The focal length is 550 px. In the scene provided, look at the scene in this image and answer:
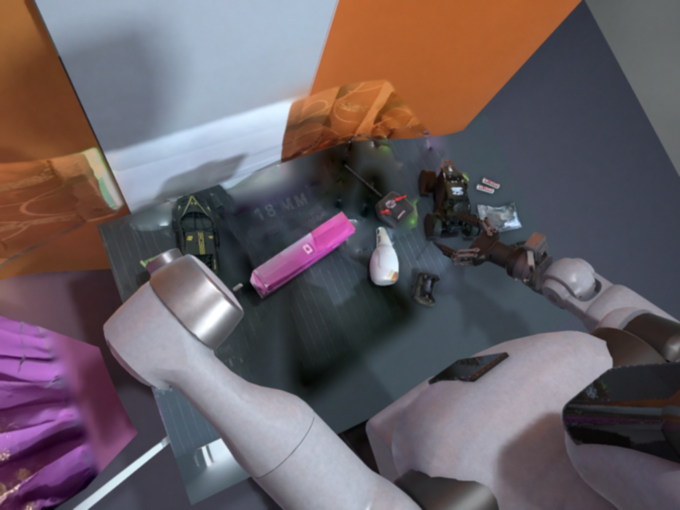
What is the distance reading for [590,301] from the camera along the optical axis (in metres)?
1.044

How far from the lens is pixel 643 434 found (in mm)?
400

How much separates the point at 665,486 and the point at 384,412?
2.109 feet

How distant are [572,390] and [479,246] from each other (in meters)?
0.606

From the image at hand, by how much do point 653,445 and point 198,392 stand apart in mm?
366

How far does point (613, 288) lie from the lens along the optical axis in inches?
40.90

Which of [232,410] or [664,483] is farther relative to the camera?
[232,410]

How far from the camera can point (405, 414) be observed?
2.400 feet

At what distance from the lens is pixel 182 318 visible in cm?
48.9

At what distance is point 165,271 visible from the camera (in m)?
0.518

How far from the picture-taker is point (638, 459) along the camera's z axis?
0.411m

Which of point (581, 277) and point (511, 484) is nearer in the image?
point (511, 484)

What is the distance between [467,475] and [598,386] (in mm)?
172

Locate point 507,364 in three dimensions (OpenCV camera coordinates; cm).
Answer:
(19.8, 13.0, 65.0)

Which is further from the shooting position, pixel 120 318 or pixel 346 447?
pixel 346 447

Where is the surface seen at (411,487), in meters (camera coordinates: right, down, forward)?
(0.076, 0.247, 0.583)

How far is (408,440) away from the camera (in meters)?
0.654
